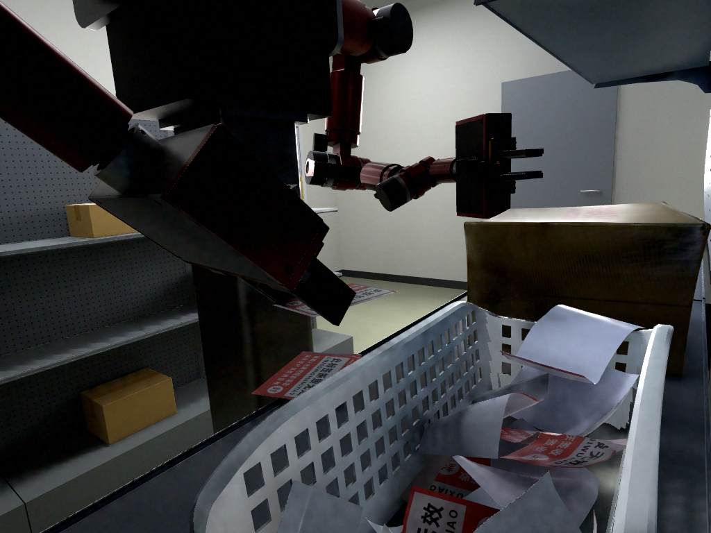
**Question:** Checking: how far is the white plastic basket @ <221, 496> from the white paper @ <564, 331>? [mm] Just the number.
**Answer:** 239

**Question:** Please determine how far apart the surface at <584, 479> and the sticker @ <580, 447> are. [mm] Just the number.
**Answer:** 38

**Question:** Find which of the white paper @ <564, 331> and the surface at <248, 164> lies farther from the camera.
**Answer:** white paper @ <564, 331>

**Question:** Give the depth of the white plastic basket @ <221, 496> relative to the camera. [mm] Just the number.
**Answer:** 147

